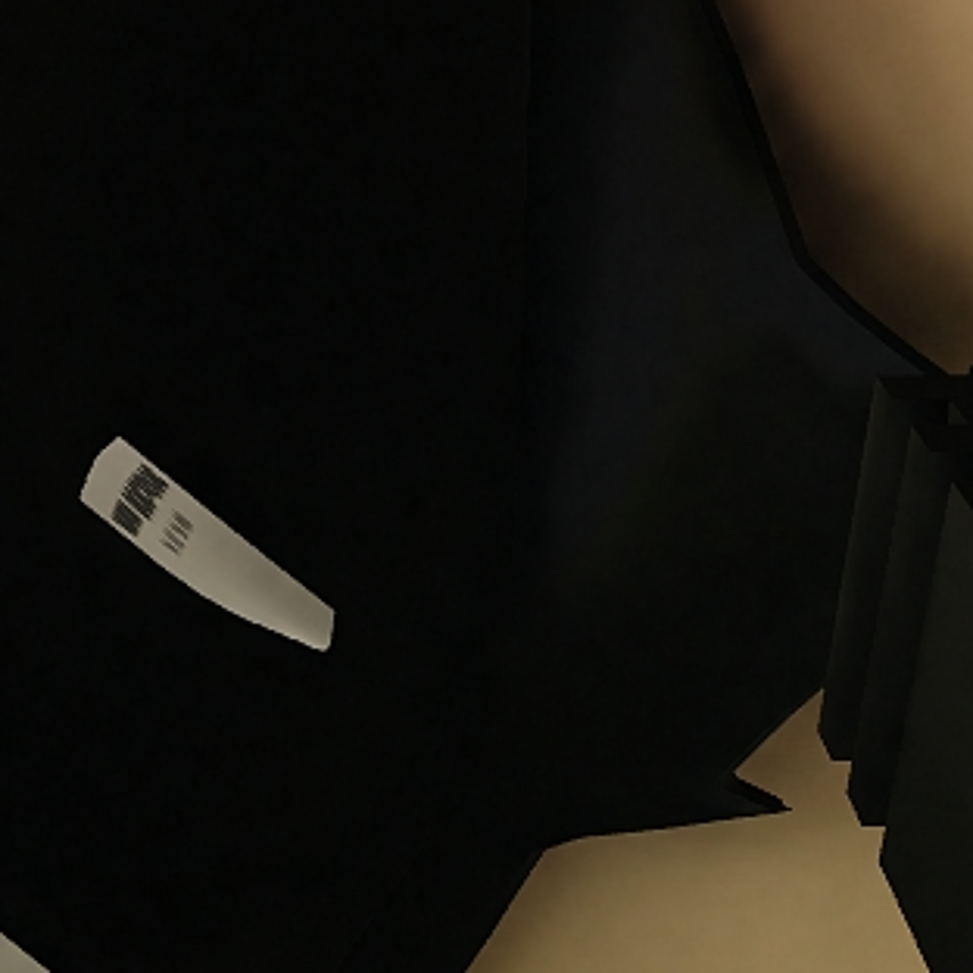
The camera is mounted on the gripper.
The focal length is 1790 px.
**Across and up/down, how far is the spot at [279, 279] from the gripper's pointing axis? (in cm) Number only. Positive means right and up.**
(0.5, -5.3)

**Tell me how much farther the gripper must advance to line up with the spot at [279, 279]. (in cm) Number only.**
15.8

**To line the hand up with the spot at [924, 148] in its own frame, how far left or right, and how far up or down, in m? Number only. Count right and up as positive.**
(0.088, -0.037)

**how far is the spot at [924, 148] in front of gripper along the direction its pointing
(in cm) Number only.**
16.4

